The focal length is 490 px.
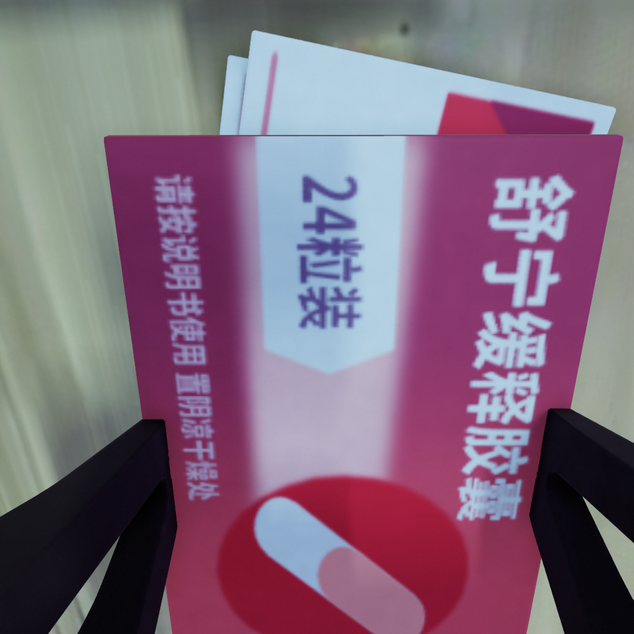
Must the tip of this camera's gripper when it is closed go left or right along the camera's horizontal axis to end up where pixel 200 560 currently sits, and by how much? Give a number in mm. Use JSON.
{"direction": "left", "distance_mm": 30}

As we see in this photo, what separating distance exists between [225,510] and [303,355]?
0.036m

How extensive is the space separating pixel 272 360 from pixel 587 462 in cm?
5.1

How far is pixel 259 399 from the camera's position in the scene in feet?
0.276

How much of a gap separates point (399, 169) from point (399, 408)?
0.131ft

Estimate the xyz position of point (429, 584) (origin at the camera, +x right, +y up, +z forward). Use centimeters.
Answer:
(2.3, -5.4, 9.8)

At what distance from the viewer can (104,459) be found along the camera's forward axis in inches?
2.79

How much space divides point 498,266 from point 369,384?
28 millimetres

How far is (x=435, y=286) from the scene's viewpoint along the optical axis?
7.7 centimetres

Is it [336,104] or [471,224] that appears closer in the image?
[471,224]

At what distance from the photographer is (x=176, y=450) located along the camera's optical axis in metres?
0.088

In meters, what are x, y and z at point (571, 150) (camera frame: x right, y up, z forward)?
(0.037, 0.024, 0.070)

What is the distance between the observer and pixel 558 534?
0.081 meters

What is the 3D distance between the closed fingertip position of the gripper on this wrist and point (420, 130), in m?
0.063

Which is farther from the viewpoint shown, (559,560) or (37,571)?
(559,560)

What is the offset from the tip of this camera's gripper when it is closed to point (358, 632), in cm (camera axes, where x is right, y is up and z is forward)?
(0.2, -4.5, 0.4)

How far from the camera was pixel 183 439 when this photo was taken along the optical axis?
8.7 centimetres

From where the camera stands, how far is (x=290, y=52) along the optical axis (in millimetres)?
97

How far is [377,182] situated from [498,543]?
0.073 meters

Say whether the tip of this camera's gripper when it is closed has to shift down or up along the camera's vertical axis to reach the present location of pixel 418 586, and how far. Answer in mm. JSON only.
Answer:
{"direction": "down", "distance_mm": 33}

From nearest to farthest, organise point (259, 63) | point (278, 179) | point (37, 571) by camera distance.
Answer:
point (37, 571) → point (278, 179) → point (259, 63)

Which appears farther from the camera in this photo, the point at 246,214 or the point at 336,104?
the point at 336,104

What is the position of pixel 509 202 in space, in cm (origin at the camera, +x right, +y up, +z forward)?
(2.9, 1.7, 7.3)

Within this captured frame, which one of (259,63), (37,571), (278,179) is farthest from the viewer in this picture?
(259,63)

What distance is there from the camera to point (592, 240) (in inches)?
2.93

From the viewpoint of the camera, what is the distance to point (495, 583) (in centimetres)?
9.8

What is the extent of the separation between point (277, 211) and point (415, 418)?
43mm
